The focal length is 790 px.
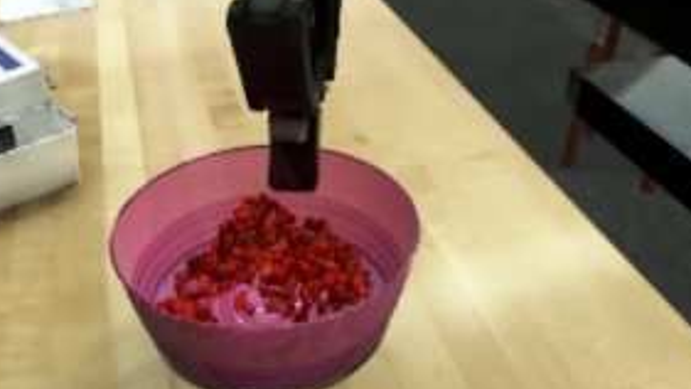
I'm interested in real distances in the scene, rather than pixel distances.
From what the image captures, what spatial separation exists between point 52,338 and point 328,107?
0.929ft

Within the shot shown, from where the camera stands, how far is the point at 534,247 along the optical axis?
472mm

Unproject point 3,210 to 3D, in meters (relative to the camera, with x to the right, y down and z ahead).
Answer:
(-0.209, 0.009, 0.482)

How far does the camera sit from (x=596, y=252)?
470mm

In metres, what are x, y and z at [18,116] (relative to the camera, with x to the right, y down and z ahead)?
(-0.199, -0.048, 0.472)

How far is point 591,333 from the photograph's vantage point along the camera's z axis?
1.365 ft

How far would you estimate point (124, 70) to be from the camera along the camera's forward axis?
657mm

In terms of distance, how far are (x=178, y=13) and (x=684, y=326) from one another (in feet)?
1.774

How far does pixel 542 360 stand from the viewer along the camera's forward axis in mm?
400

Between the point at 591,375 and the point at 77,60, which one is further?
the point at 77,60

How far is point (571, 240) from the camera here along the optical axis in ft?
1.572

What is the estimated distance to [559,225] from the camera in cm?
49.1

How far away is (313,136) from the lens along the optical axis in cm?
34.8

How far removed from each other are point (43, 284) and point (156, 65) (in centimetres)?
28.1

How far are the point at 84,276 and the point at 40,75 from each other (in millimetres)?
129
